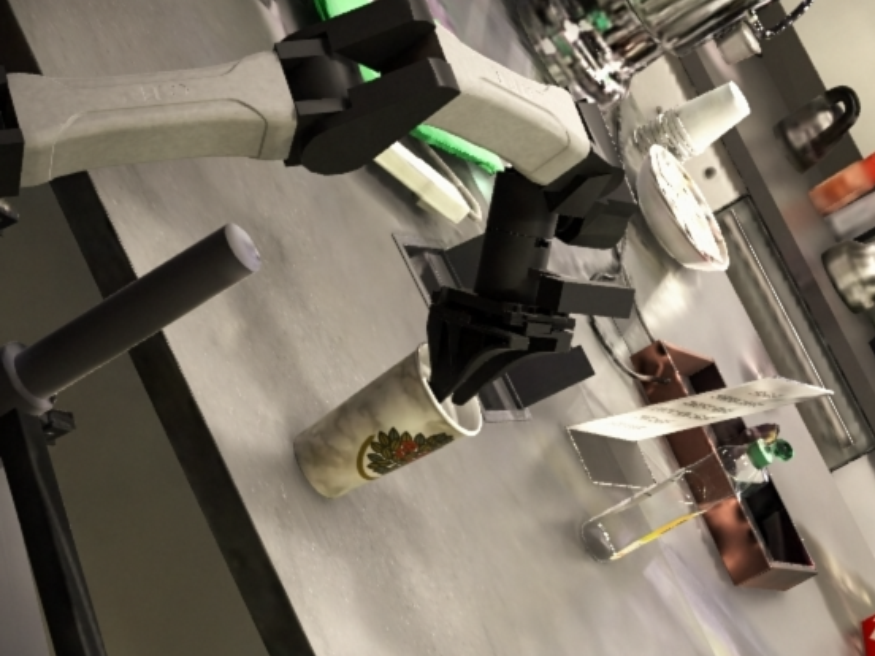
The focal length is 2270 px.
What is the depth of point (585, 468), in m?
2.568
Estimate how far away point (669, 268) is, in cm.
329.4
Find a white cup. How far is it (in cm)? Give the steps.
Location: (385, 404)
Edge pixels: (356, 392), (408, 462)
Size in pixels = sqrt((408 - 356)^2 + (462 - 392)^2) = 87 px
True size ≈ 7.5 cm
Distance from the camera = focal length * true size / size in pixels = 2270 * 7.5 / 87 = 195.7 cm
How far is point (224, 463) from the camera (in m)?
1.851
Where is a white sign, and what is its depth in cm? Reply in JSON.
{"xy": [606, 461], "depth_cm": 263.8}
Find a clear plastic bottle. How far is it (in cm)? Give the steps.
Location: (631, 530)
Edge pixels: (587, 546), (785, 440)
Size in pixels = sqrt((785 - 587)^2 + (546 - 440)^2) = 225 px
True size ≈ 24.3 cm
Distance from the camera = focal length * true size / size in pixels = 2270 * 24.3 / 225 = 245.2 cm
